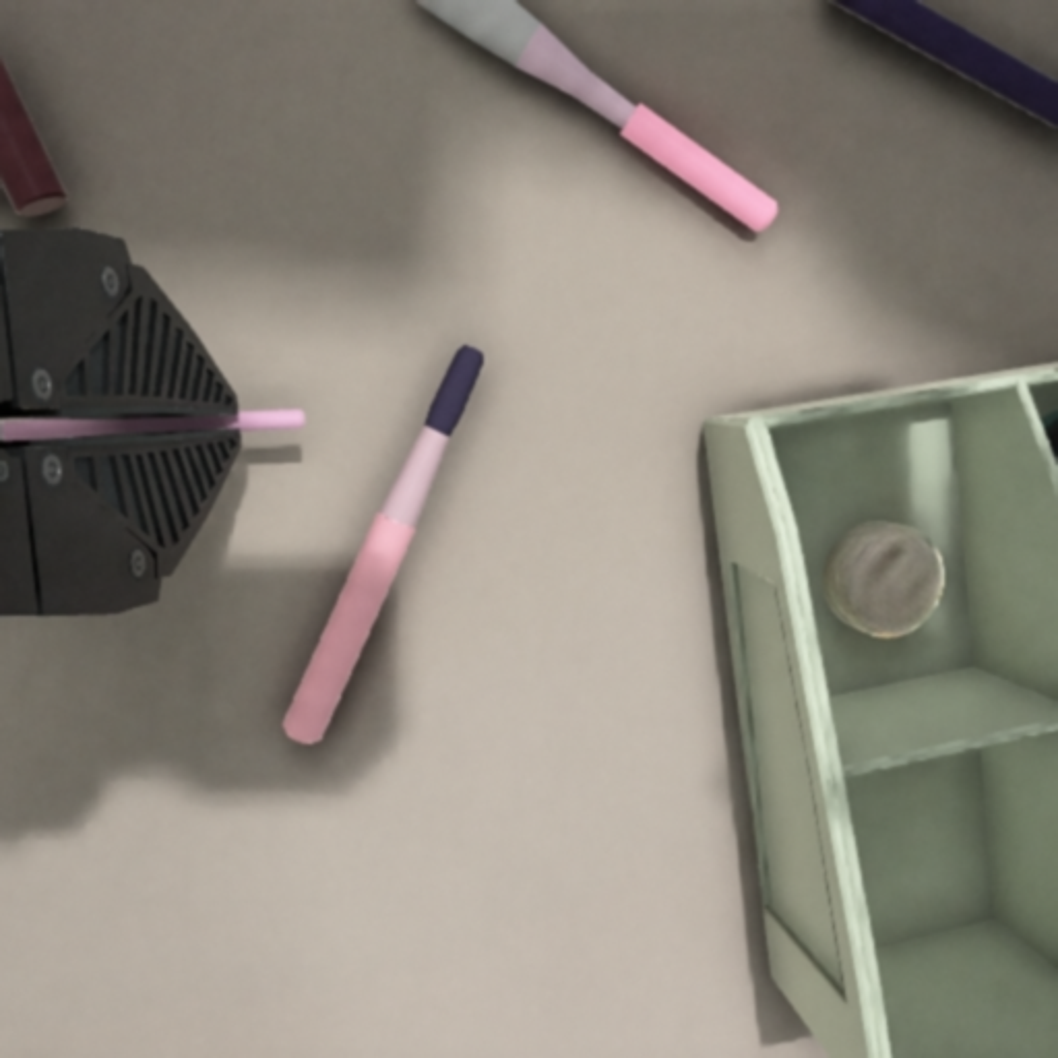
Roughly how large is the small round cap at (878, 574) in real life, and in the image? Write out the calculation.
Real span ≈ 3.3 cm
Edges: (830, 551), (937, 604)
Span in the image = √((937 − 830)² + (604 − 551)²) = 119 px
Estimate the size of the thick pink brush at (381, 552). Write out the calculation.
Real span ≈ 11.0 cm
Edges: (297, 741), (474, 347)
Span in the image = √((474 − 297)² + (741 − 347)²) = 432 px
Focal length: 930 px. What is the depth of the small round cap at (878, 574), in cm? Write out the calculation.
Depth = focal length × real span / span in the image = 930 × 3.3 / 119 = 25.8 cm
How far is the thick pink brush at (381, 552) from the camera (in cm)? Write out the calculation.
Depth = focal length × real span / span in the image = 930 × 11.0 / 432 = 23.7 cm
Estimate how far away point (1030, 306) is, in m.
0.268
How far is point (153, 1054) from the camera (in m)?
0.253
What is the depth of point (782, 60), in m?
0.248
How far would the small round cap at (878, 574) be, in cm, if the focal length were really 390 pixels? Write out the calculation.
Depth = focal length × real span / span in the image = 390 × 3.3 / 119 = 10.8 cm
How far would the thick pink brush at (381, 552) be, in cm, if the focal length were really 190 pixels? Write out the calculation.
Depth = focal length × real span / span in the image = 190 × 11.0 / 432 = 4.8 cm
